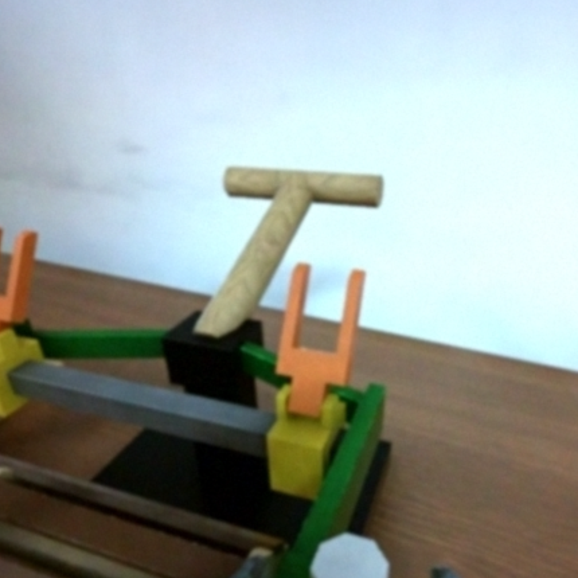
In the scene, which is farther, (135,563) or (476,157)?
(476,157)

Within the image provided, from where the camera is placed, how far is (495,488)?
29.3 cm

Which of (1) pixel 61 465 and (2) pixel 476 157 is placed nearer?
(1) pixel 61 465

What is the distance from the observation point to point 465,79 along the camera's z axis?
382 millimetres

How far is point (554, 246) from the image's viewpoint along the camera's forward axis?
0.39 metres

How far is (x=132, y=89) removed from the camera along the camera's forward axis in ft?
1.80

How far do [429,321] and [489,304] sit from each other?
0.207 feet

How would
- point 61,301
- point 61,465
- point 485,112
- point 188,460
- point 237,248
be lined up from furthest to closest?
1. point 61,301
2. point 237,248
3. point 485,112
4. point 61,465
5. point 188,460

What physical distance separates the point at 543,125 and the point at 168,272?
0.46 m

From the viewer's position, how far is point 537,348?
0.42m

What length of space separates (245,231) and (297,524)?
0.36m

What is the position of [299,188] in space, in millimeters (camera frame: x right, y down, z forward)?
(8, -63, 310)

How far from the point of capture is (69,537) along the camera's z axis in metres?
0.11

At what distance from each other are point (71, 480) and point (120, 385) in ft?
0.20

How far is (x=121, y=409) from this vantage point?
0.19 m

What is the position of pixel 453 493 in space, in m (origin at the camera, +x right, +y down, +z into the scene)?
(0.109, 0.136, 0.292)

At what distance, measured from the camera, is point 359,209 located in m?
0.47

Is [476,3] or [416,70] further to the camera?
[416,70]

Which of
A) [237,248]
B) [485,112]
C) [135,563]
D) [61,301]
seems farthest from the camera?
[61,301]

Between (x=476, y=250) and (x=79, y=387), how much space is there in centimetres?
35.0

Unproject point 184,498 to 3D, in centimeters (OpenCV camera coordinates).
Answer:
(-6.1, 12.5, 27.4)

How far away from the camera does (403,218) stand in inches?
17.58

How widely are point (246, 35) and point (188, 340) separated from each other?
1.133ft
